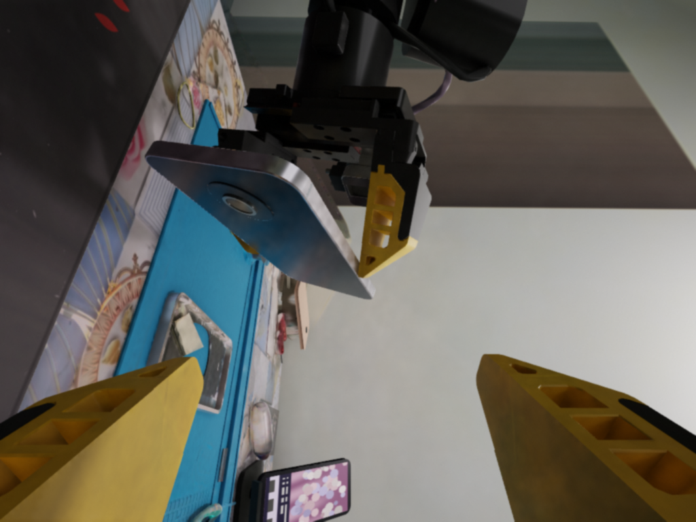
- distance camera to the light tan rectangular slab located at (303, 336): 0.66 meters
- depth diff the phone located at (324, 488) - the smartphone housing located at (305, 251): 0.30 meters
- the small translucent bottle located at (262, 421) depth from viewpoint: 0.50 meters
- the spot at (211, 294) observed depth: 0.35 meters
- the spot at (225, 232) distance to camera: 0.39 meters
